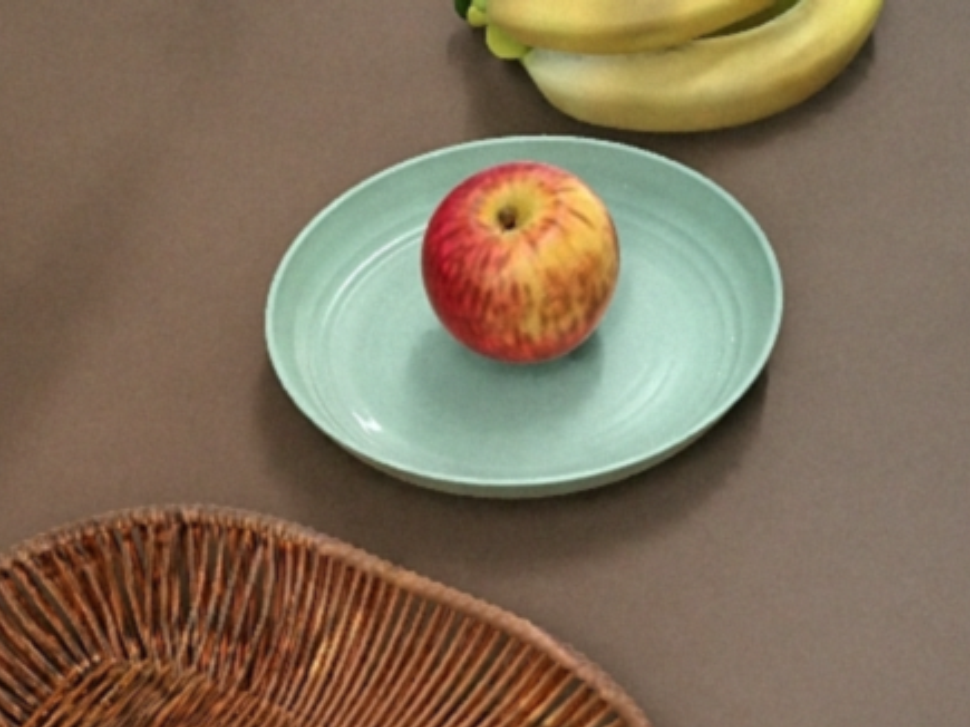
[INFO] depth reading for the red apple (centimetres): 61.3
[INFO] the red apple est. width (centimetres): 7.3
